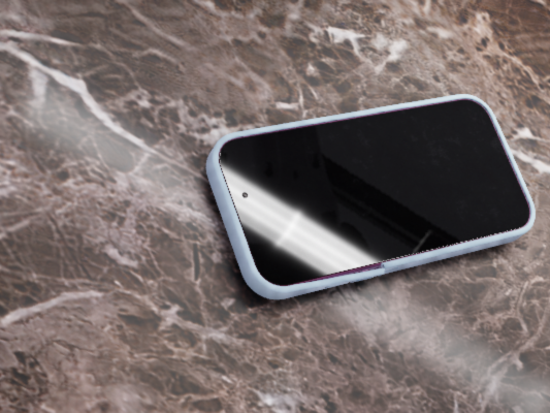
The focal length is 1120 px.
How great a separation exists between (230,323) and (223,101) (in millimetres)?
107

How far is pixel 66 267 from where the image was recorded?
0.450 m

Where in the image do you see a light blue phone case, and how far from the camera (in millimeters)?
(225, 205), 474 millimeters

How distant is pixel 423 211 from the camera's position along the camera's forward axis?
50.7 centimetres

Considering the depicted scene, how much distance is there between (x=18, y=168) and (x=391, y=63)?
0.195 meters

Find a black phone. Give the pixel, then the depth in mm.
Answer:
[336,195], 494 mm

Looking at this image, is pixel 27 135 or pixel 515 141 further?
pixel 515 141

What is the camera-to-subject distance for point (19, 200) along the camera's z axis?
1.494 feet

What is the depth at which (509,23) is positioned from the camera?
0.592 metres

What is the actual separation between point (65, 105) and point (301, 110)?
110 millimetres

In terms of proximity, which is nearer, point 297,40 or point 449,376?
point 449,376

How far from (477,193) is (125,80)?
17.0 centimetres

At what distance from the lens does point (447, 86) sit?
1.832ft

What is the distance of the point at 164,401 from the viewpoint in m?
0.440

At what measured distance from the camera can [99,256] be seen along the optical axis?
0.457m

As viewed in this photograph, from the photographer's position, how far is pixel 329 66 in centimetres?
53.9

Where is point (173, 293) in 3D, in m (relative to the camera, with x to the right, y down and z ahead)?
(-0.042, 0.036, 0.461)

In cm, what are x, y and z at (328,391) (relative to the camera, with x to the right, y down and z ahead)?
(2.2, 7.7, 46.6)

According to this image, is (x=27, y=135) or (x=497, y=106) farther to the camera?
(x=497, y=106)
